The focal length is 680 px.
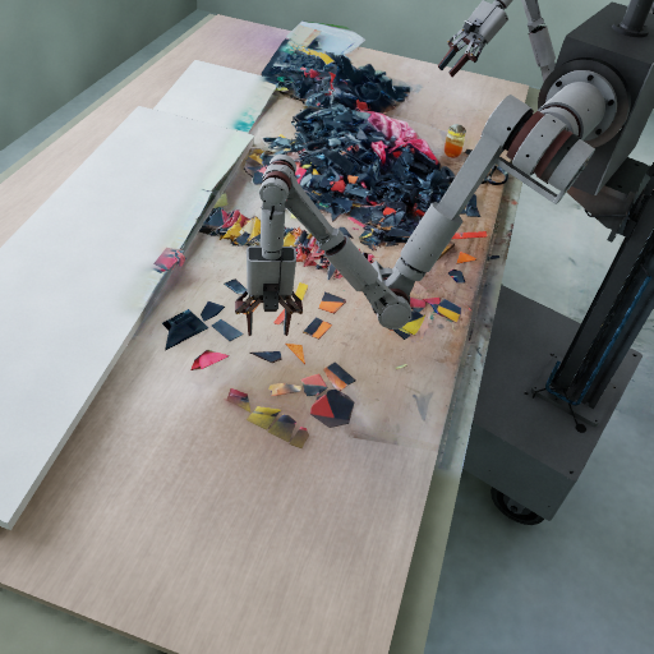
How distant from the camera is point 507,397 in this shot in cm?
181.7

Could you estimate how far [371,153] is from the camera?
1.846 m

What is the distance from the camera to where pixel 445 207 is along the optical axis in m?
1.217

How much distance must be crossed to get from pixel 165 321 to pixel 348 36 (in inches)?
64.12

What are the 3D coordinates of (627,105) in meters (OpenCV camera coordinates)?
(0.538, -0.396, 1.212)

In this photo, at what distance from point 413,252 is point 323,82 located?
1050 mm

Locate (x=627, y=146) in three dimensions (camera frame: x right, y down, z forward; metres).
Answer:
(0.633, -0.380, 1.426)

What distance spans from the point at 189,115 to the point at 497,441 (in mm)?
1261

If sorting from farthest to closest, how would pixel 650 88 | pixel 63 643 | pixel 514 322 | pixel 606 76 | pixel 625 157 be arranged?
pixel 514 322 > pixel 625 157 > pixel 650 88 > pixel 606 76 > pixel 63 643

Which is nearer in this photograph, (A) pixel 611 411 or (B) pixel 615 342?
(B) pixel 615 342

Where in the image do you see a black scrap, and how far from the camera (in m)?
(182, 323), 1.404 m

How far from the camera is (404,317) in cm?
128.6

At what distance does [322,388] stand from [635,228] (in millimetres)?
747

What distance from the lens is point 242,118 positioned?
2.000 m

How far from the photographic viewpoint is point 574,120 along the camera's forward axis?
114.3cm

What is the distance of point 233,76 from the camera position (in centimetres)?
218.9

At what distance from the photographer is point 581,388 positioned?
178.5cm

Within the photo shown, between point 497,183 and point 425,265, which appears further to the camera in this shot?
point 497,183
